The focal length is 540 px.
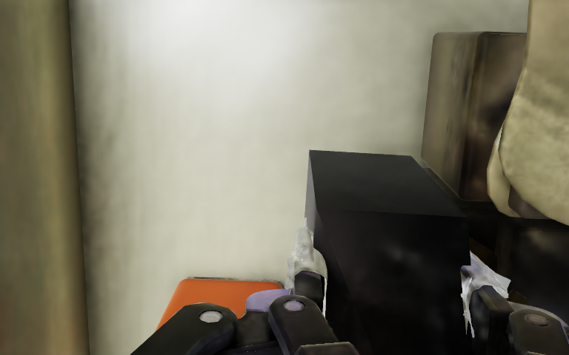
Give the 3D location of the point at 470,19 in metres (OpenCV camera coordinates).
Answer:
(0.112, -0.095, 0.327)

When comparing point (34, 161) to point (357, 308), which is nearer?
point (357, 308)

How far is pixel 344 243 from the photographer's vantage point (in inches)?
6.06

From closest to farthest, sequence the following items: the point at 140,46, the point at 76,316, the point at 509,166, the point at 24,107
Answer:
the point at 509,166, the point at 24,107, the point at 140,46, the point at 76,316

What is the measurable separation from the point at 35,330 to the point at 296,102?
20.1 centimetres

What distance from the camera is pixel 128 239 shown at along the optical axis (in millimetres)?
367

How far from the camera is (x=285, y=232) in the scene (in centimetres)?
36.4

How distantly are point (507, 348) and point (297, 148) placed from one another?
234mm

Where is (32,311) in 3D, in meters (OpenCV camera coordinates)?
(-0.138, 0.074, 0.298)

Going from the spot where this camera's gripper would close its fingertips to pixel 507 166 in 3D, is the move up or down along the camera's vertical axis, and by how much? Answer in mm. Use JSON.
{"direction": "up", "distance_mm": 37}

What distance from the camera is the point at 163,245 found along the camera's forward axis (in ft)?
1.206

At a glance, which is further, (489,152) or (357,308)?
(489,152)

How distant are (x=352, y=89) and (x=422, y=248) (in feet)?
0.654

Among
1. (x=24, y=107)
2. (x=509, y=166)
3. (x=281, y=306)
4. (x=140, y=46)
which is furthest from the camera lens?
(x=140, y=46)

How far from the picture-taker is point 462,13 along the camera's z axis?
32.6 centimetres

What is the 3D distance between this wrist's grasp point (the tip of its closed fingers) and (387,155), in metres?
0.075

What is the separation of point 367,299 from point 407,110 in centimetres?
21.5

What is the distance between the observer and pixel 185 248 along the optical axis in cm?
36.8

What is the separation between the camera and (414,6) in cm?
32.6

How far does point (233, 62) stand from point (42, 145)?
0.120 meters

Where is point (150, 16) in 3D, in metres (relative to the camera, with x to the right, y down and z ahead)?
(-0.081, -0.098, 0.330)

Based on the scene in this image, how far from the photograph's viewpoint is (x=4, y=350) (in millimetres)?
271

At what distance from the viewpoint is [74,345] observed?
1.183 feet

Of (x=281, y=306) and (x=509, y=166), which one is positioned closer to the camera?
(x=281, y=306)

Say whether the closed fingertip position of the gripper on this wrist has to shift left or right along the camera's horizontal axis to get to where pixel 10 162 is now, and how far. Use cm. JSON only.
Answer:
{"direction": "left", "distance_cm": 16.5}

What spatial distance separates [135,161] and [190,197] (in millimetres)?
42

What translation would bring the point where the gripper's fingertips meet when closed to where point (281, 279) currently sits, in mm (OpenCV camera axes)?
(-32, 38, 201)
